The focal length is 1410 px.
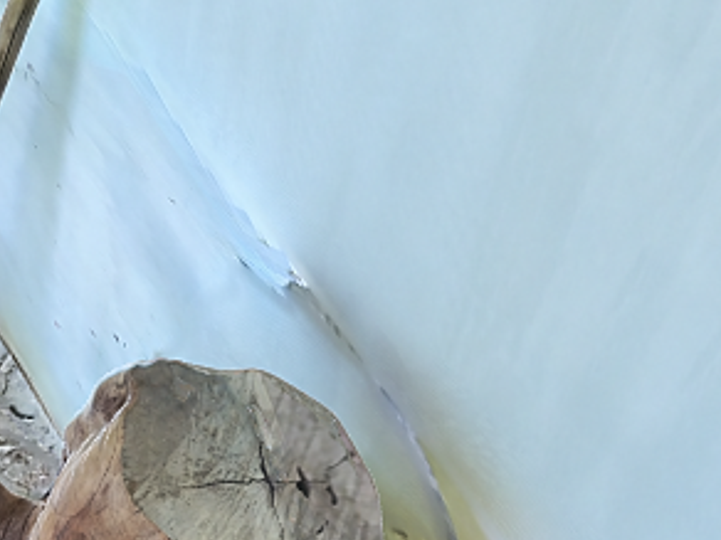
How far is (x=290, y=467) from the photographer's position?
1.490m

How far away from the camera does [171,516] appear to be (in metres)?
1.403

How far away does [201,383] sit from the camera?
58.87 inches

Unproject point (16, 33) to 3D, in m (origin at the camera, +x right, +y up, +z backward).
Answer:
(-0.497, 0.342, -1.987)

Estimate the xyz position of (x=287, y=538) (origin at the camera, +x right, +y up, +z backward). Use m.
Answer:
(-0.075, -0.268, -1.448)

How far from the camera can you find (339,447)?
152.7 centimetres

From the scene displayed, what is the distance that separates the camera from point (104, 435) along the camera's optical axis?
1454 mm

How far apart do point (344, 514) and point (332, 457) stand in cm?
6.2

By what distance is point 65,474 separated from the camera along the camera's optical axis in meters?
1.508

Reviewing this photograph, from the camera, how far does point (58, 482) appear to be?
4.994 ft

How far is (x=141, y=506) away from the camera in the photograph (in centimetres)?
139.4

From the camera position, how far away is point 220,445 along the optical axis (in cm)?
146.8

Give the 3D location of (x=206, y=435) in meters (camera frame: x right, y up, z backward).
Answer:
(-0.160, -0.170, -1.467)

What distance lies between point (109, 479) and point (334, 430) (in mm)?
254
